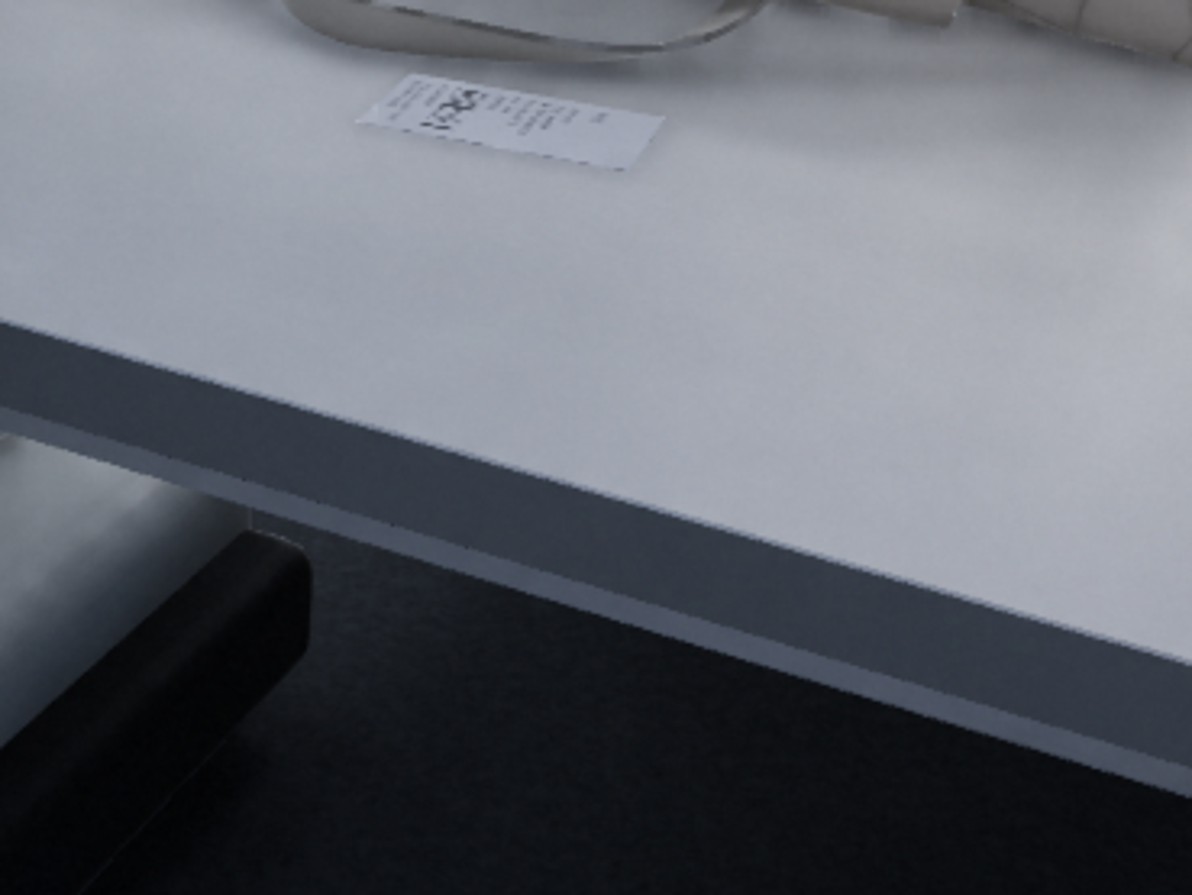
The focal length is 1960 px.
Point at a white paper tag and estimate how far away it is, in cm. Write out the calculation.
Location: (499, 114)
Edge pixels: (381, 97), (648, 145)
Span in the image = sqrt((648 - 381)^2 + (145 - 97)^2) = 271 px
Actual span: about 9.1 cm
Depth = focal length * actual span / span in the image = 1960 * 9.1 / 271 = 65.8 cm
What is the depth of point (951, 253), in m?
0.574
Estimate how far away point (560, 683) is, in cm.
161.9
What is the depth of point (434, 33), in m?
0.684
